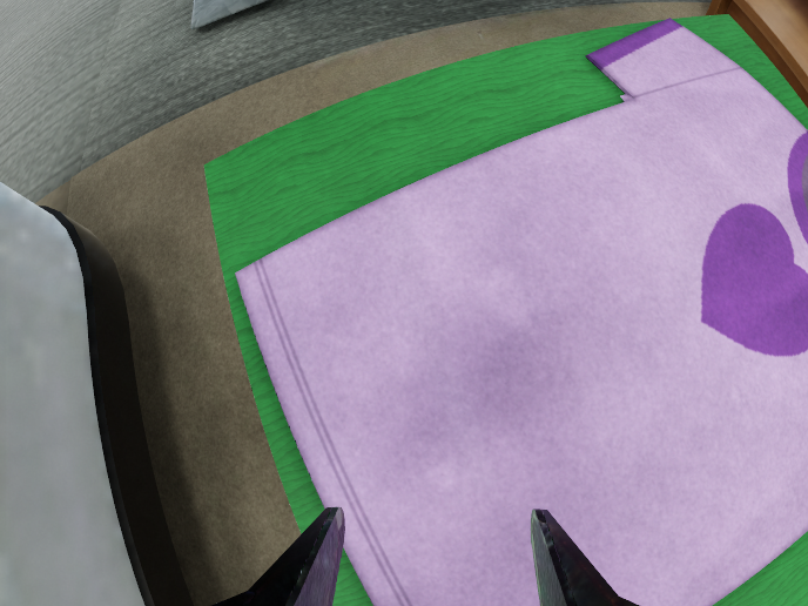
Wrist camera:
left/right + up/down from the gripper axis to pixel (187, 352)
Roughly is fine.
left 22 cm, down 7 cm
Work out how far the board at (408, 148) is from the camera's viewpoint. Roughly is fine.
27 cm
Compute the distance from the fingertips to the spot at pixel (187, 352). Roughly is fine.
34 cm
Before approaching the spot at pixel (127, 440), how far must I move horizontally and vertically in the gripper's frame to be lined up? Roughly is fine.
left 21 cm, down 9 cm
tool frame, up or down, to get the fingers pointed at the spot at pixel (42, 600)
down
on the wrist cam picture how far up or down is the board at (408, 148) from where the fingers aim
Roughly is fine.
up 8 cm
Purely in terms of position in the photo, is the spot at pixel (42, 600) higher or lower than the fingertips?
lower
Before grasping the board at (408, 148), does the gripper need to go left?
yes
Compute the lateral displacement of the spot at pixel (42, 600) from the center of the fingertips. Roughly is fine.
left 20 cm
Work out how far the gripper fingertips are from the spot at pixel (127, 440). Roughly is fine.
28 cm
